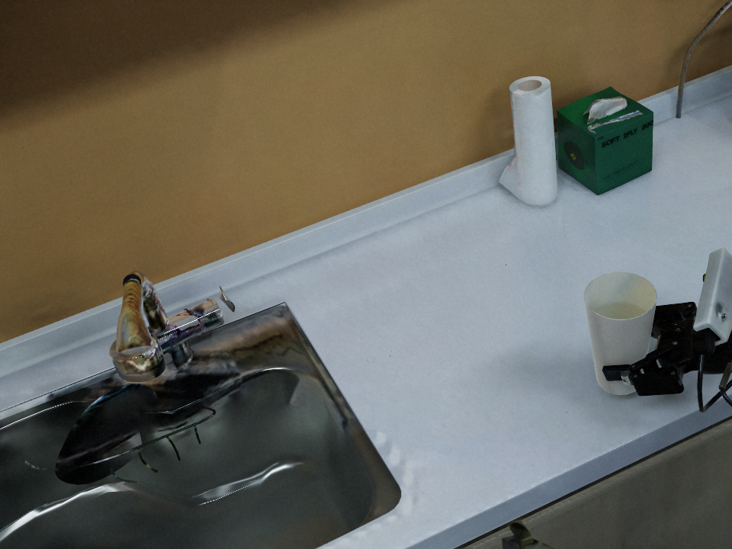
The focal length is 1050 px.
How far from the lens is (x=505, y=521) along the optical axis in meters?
1.318

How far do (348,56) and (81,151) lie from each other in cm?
41.5

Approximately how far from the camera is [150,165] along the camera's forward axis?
155.1 cm

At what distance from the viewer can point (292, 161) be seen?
64.86 inches

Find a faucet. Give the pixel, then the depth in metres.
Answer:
(148, 347), 1.260 metres

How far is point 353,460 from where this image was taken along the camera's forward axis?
146.0cm

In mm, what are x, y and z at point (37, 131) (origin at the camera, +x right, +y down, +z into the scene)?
(-450, -196, 1452)

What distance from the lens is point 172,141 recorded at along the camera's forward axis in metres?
1.544

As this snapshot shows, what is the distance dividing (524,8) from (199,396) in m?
0.791

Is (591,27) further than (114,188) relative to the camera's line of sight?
Yes

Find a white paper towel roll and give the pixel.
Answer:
[534, 158]

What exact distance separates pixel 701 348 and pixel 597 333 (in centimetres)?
12.3

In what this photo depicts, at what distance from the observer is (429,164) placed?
1.762 m

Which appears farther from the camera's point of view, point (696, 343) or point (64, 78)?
point (64, 78)

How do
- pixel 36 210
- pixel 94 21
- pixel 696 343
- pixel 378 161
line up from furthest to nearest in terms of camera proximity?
pixel 378 161 → pixel 36 210 → pixel 94 21 → pixel 696 343

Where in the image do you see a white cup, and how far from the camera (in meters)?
[635,297], 1.322 meters

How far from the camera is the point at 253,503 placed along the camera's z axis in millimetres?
1617

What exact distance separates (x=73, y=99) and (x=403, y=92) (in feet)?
1.674

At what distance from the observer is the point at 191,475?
159.3 cm

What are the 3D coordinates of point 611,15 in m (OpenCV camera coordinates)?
(0.409, -0.432, 1.750)

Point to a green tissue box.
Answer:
(627, 133)
